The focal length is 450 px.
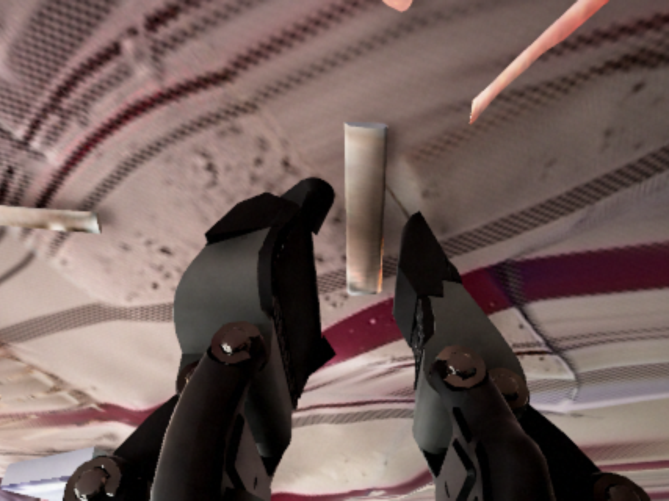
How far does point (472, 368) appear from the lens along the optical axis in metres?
0.08

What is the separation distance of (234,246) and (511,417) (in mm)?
58

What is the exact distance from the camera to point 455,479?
7.7 cm

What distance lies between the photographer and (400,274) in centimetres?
11.3

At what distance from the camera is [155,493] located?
2.44 inches

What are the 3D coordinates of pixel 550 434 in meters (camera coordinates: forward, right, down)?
(0.086, 0.041, 0.035)

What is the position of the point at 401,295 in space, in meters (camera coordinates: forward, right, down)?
(0.115, 0.017, 0.011)

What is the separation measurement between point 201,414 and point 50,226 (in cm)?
10.5

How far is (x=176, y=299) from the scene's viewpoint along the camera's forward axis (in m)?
0.09

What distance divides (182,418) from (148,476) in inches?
0.98

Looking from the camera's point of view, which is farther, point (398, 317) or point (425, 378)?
point (398, 317)

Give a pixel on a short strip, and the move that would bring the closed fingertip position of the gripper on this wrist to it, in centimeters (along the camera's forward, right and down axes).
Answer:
(361, 230), offset (0.2, -0.1, -0.1)

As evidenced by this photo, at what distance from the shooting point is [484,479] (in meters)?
0.07

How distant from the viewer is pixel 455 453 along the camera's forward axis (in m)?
0.08

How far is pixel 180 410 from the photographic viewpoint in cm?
7.0

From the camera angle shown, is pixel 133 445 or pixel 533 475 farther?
pixel 133 445

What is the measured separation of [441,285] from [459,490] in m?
0.04
